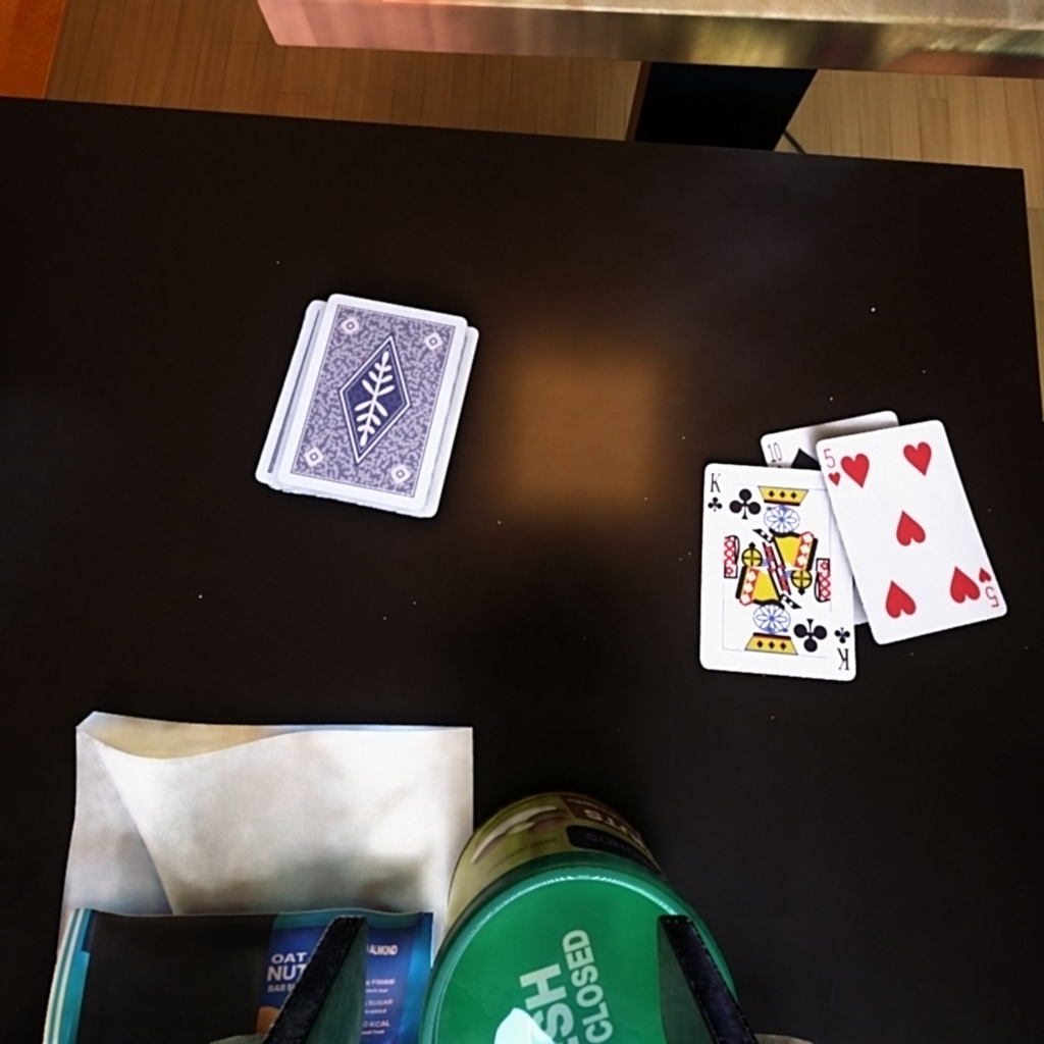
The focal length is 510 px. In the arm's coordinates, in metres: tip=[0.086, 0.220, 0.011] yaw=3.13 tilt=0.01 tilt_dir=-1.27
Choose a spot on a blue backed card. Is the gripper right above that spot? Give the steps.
Blue backed card: pixel (343, 448)
Where the gripper would land: (518, 783)
Gap right in the picture ≈ -0.074 m
Gap up in the picture ≈ 0.138 m
Picture right, in the arm's axes = (cos(yaw), sin(yaw)) = (cos(3.13), sin(3.13)) = (-1.000, 0.012)
Picture up, in the arm's axes = (-sin(yaw), cos(yaw)) = (-0.012, -1.000)
Move = gap right × picture right + gap up × picture up = -0.074 × (-1.000, 0.012) + 0.138 × (-0.012, -1.000) = (0.072, -0.139) m
Target = tip + move = (0.086, 0.220) + (0.072, -0.139) = (0.158, 0.081) m
Distance to move = √(0.072² + (-0.139)²) = 0.157 m
Lined up (within 0.02 m)? 0.157 ≥ 0.02, so no
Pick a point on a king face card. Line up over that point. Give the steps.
King face card: pixel (774, 555)
Where the gripper would land: (518, 783)
Gap right in the picture ≈ 0.111 m
Gap up in the picture ≈ 0.092 m
Picture right, in the arm's axes = (cos(yaw), sin(yaw)) = (cos(3.13), sin(3.13)) = (-1.000, 0.012)
Picture up, in the arm's axes = (-sin(yaw), cos(yaw)) = (-0.012, -1.000)
Move = gap right × picture right + gap up × picture up = 0.111 × (-1.000, 0.012) + 0.092 × (-0.012, -1.000) = (-0.112, -0.091) m
Target = tip + move = (0.086, 0.220) + (-0.112, -0.091) = (-0.026, 0.129) m
Distance to move = √((-0.112)² + (-0.091)²) = 0.144 m
Lined up already (within 0.02 m)? 0.144 ≥ 0.02, so no
